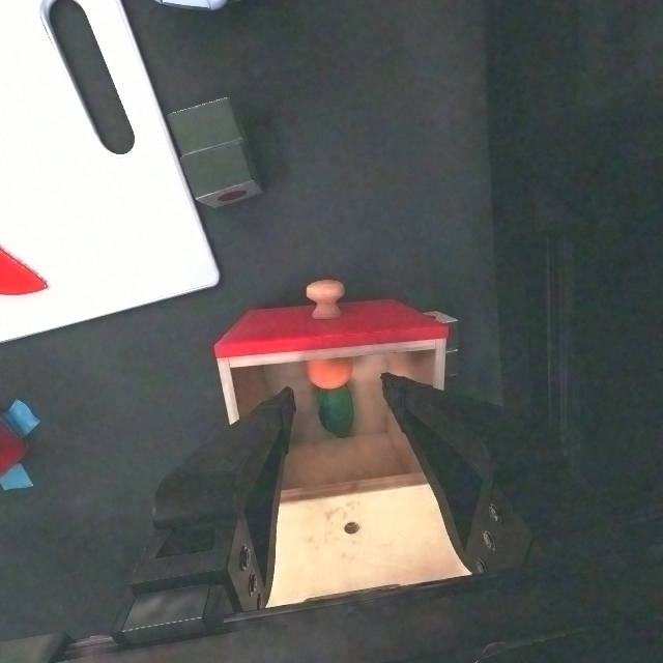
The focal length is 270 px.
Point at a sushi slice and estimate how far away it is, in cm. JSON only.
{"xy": [200, 121], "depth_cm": 15.2}
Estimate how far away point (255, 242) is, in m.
0.206
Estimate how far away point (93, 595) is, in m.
0.282
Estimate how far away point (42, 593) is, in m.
0.275
